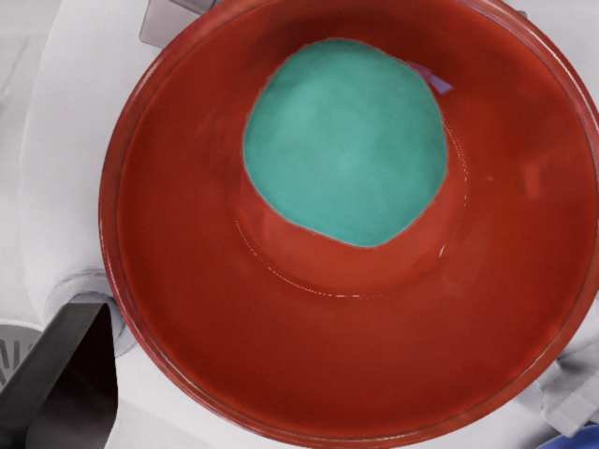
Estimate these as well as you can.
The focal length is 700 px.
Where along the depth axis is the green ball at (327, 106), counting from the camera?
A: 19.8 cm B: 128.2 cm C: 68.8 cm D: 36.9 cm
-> A
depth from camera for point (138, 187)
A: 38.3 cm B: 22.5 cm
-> B
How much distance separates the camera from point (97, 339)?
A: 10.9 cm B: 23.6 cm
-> A
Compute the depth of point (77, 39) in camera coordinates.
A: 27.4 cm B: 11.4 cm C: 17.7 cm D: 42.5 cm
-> A
